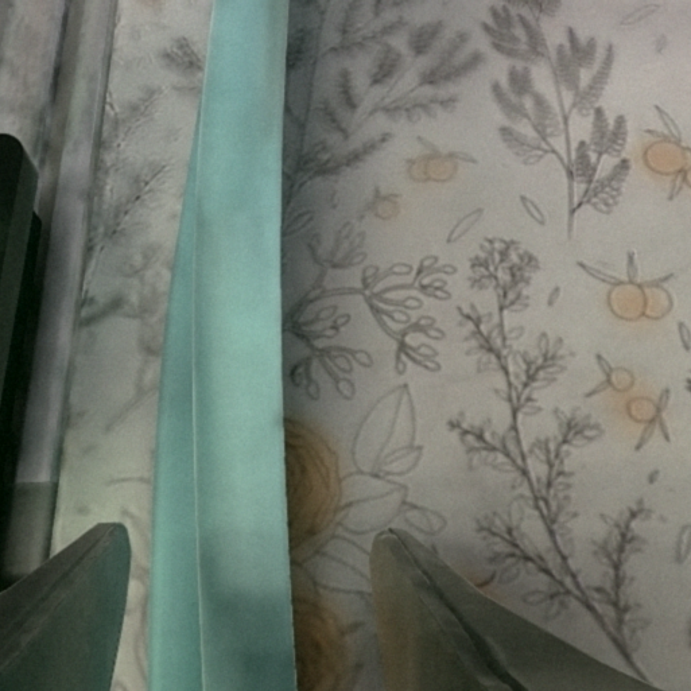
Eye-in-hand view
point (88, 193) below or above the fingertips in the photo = above
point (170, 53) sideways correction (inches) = left: 1.2
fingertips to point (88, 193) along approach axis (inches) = 5.5
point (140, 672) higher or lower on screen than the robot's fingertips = lower
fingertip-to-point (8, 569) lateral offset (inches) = left: 2.5
